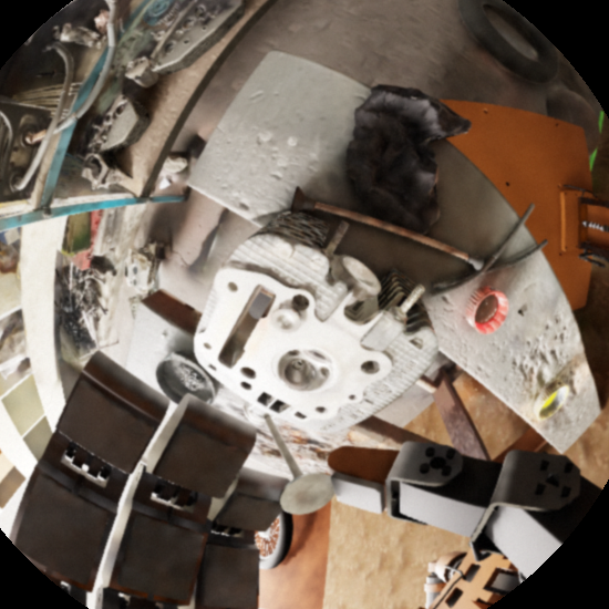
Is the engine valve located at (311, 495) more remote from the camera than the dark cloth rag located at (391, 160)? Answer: No.
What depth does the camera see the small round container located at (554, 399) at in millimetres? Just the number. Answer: 277
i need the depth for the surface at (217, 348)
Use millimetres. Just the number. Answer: 201
